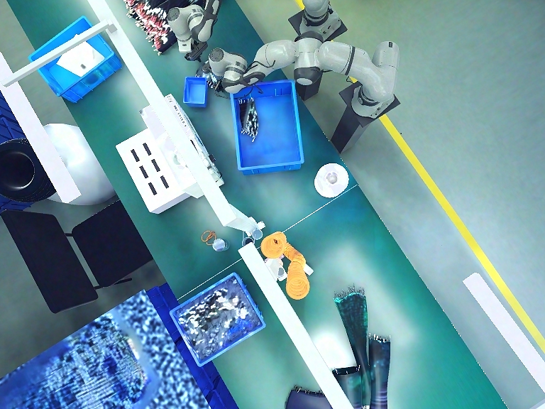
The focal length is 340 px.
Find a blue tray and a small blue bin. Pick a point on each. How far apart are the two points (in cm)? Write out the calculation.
Blue tray: at (246, 336), depth ≈ 164.5 cm
Small blue bin: at (199, 86), depth ≈ 193.0 cm
Gap across the image ≈ 134.2 cm
Depth gap = 193.0 - 164.5 = 28.5 cm
Straight-line distance = √(gap across the image² + depth gap²) = √(134.2² + 28.5²) = 137.2 cm
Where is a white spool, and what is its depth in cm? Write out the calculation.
Pixel: (327, 183)
Edges: (318, 193), (343, 168)
Size in pixels = √((343 - 318)² + (193 - 168)²) = 35 px
True size ≈ 19.5 cm
Distance from the camera = focal length × true size / size in pixels = 340 × 19.5 / 35 = 189.4 cm
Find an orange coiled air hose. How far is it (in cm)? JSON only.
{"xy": [301, 285], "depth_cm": 106.9}
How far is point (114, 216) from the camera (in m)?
2.13
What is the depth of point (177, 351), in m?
2.04
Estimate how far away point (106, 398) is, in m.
2.02
